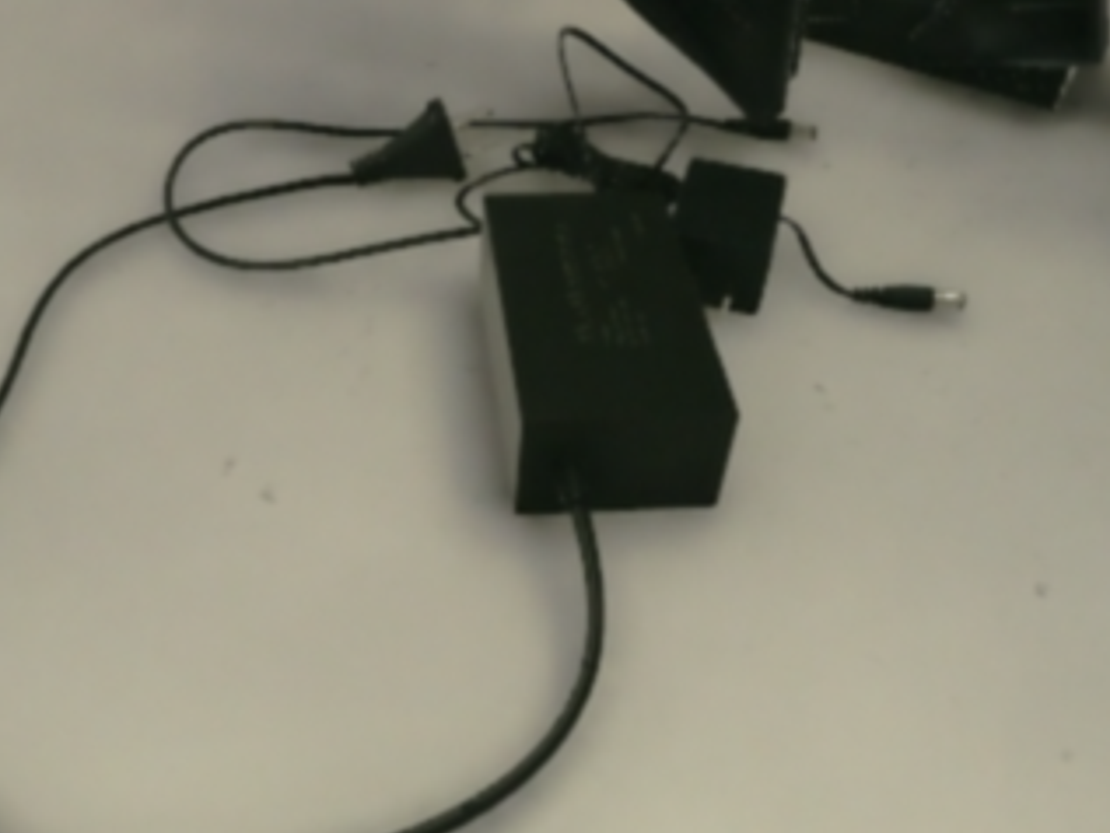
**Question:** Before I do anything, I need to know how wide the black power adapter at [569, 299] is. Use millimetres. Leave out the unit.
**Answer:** 65

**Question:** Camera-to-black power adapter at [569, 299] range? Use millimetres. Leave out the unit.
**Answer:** 344

